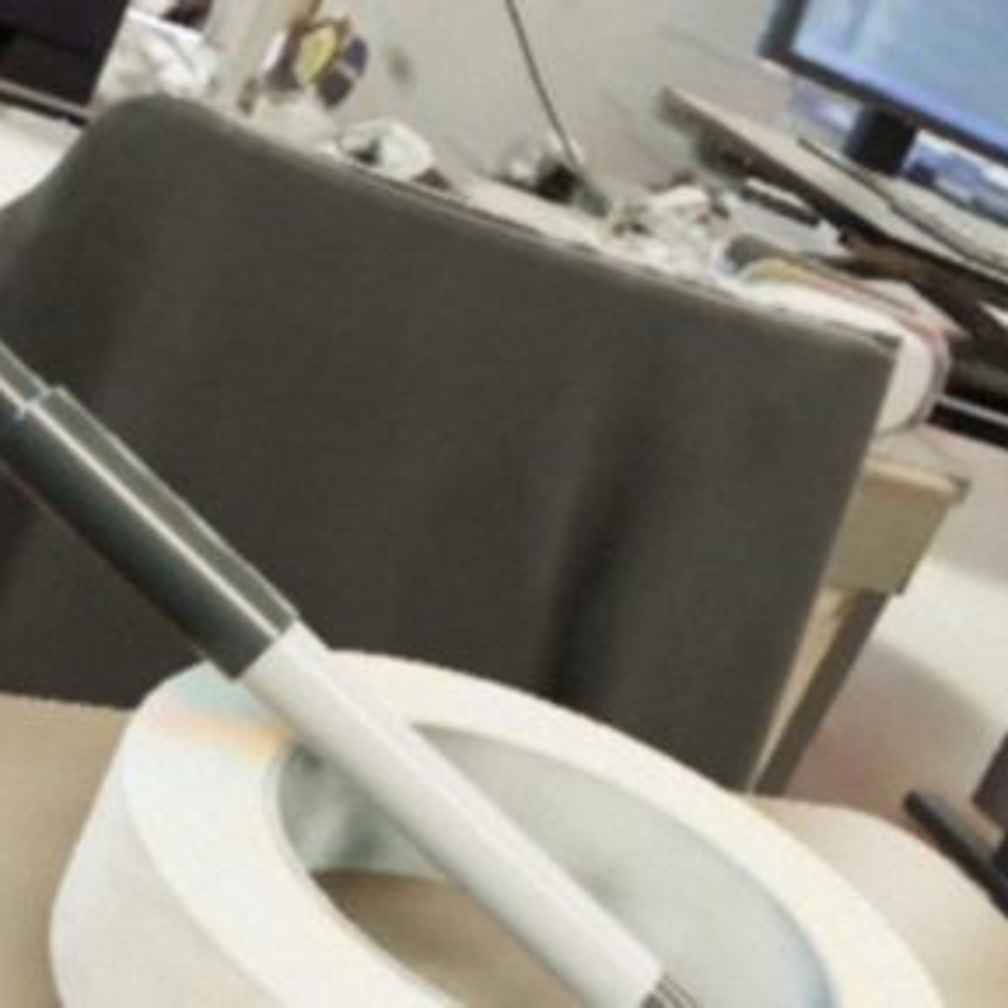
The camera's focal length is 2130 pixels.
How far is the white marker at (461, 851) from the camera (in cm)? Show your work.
Actual size ≈ 1.0 cm
Edges: (441, 874), (499, 812)
Apparent size = sqrt((499 - 441)^2 + (874 - 812)^2) = 85 px
Distance from the camera = focal length * actual size / apparent size = 2130 * 1.0 / 85 = 25.1 cm
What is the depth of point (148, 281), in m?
0.907
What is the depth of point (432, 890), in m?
0.302
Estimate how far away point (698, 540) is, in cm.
109.2
